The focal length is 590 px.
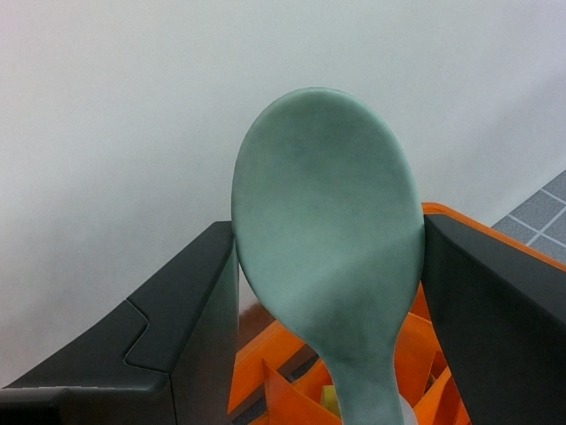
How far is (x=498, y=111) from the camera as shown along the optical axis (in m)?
0.39

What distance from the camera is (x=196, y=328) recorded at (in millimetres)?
69

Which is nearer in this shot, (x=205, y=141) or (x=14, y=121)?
(x=14, y=121)

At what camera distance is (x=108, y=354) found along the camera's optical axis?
62mm

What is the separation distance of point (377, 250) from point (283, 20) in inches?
5.73

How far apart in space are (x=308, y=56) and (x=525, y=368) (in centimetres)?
19.4

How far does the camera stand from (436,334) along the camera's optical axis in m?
0.10

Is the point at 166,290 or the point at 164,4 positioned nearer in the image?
the point at 166,290

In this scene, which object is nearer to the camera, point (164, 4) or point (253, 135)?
point (253, 135)

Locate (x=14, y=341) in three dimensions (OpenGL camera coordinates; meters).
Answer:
(-0.102, -0.049, -0.221)

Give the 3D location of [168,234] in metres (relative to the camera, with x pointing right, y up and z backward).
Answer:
(-0.048, -0.009, -0.246)

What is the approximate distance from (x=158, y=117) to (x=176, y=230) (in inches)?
2.16

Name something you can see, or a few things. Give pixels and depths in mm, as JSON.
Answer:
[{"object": "green spoon", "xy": [321, 271], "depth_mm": 110}]

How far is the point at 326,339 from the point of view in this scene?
111 mm

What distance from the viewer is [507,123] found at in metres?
0.41

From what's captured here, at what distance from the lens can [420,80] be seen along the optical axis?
0.31m

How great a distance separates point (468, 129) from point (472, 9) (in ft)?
0.28

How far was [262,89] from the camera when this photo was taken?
0.24m
